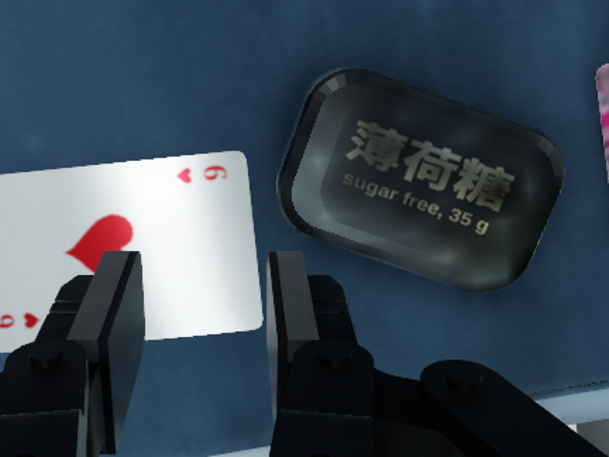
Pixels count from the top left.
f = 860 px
**Question:** Camera distance of the black tin at (417, 186)? Measure in cm. Number only.
**Answer:** 23.6

**Question:** Which is further into the scene, the spot at (90, 429) or the spot at (468, 216)?
**Answer:** spot at (468, 216)

**Question:** Is the spot at (103, 337) in excess of 8 cm from the lens? True or false?
**Answer:** true

**Question:** Which object, the spot at (322, 129) or the spot at (357, 453), has more distance to the camera?
**Answer:** spot at (322, 129)

**Question:** Which object lies further away from the lens, the spot at (119, 308) or the spot at (522, 153)?
**Answer:** spot at (522, 153)

**Question:** Measure the straight-line distance from the black tin at (417, 186) to the spot at (468, 216). Measure in cm. Number only.
**Answer:** 1.6

